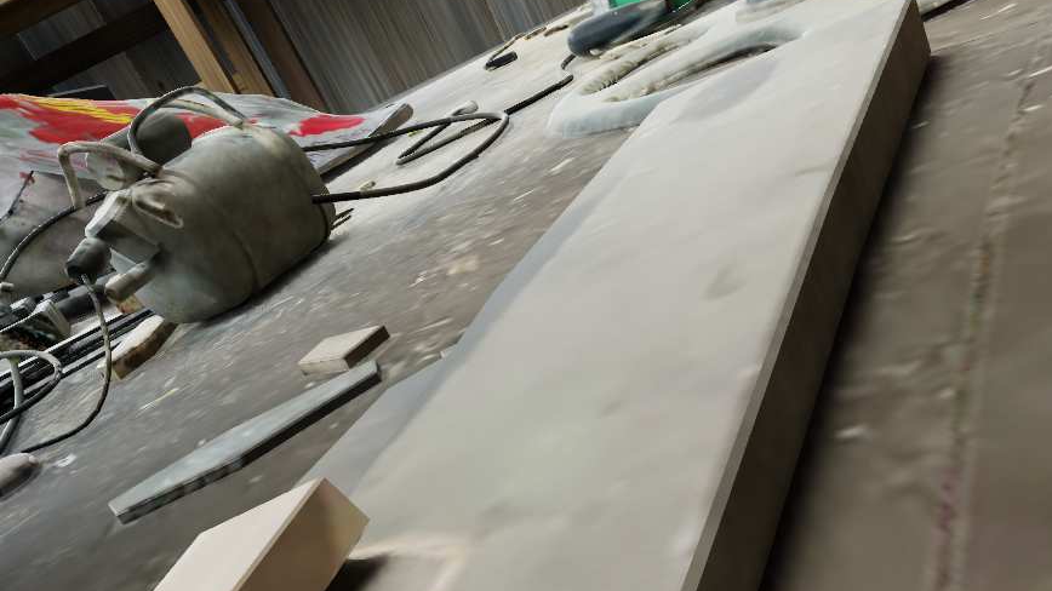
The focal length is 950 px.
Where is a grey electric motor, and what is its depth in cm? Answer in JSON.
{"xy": [234, 223], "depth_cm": 72.5}
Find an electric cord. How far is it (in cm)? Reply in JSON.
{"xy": [338, 196], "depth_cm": 78.2}
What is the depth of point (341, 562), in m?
0.234
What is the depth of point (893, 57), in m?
0.454
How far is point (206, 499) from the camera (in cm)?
40.0
